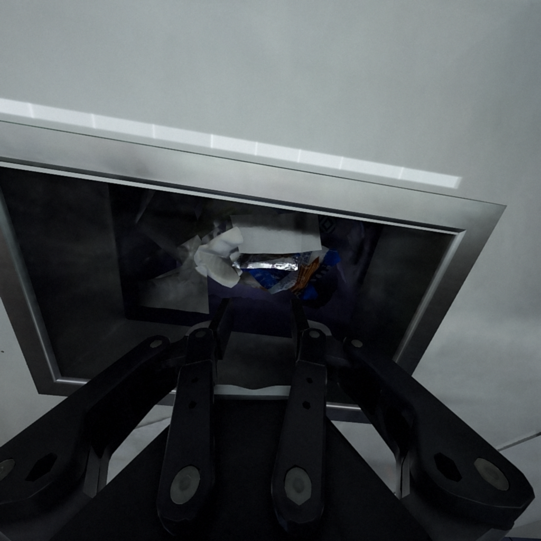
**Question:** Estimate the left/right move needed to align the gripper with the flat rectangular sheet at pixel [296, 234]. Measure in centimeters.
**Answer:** Roughly 4.1 cm right.

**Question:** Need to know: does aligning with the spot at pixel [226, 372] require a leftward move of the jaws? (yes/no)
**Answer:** Yes

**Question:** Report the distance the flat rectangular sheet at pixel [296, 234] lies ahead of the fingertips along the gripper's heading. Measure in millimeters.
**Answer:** Approx. 126 mm.

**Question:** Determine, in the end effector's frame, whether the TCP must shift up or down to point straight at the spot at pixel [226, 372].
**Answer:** Shift down.

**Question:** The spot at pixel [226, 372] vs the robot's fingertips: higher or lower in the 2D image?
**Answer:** The spot at pixel [226, 372] is lower in the 2D image.

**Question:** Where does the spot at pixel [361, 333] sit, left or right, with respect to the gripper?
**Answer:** right

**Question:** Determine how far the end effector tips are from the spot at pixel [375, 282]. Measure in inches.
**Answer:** The gap is 4.5 in.

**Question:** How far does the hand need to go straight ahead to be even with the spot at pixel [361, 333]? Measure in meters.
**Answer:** Roughly 0.034 m.

